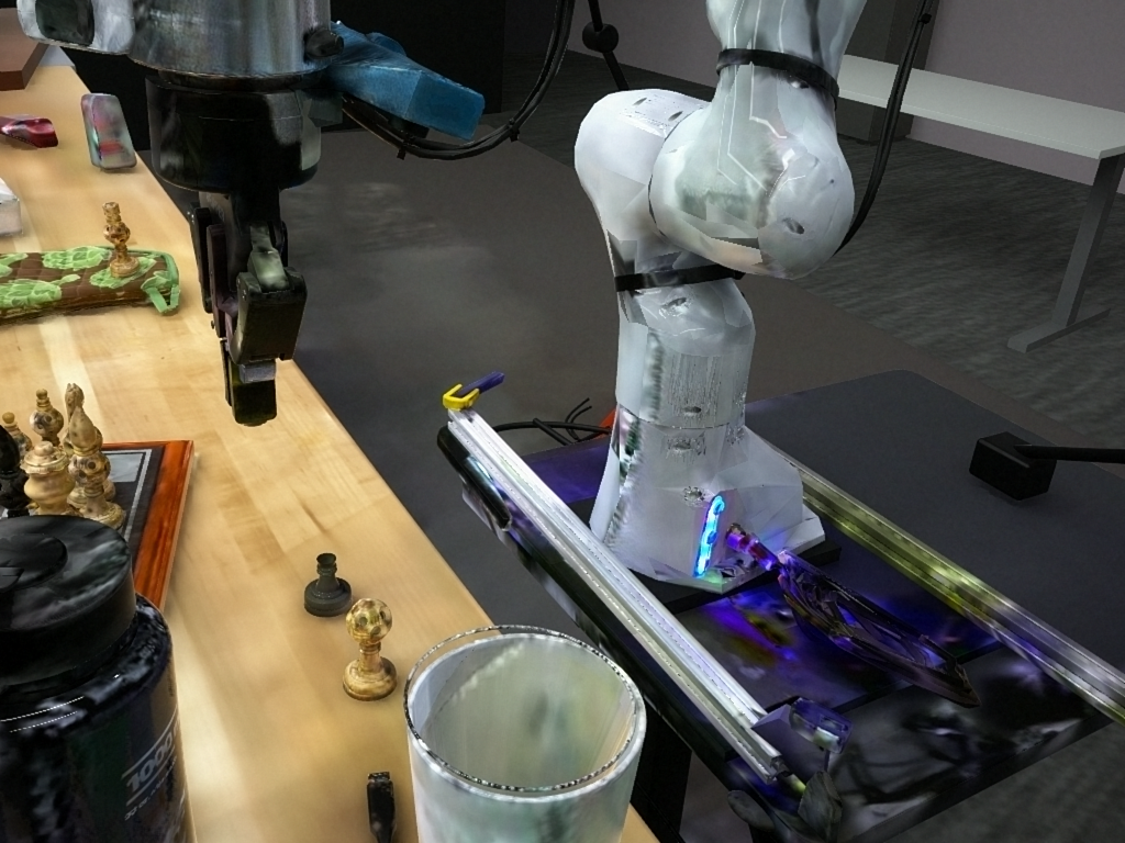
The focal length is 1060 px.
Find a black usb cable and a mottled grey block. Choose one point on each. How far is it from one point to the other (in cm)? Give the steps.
Black usb cable: at (382, 807), depth ≈ 52.9 cm
Mottled grey block: at (108, 147), depth ≈ 150.9 cm
Gap across the image ≈ 80.6 cm
Depth gap = 150.9 - 52.9 = 98.0 cm
Straight-line distance = √(gap across the image² + depth gap²) = √(80.6² + 98.0²) = 126.9 cm
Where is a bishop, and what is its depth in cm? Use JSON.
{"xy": [88, 460], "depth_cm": 68.1}
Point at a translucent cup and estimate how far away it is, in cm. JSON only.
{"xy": [519, 735], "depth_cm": 49.8}
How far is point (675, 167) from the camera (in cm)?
76.6
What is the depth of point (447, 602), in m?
0.694
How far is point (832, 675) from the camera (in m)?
0.840
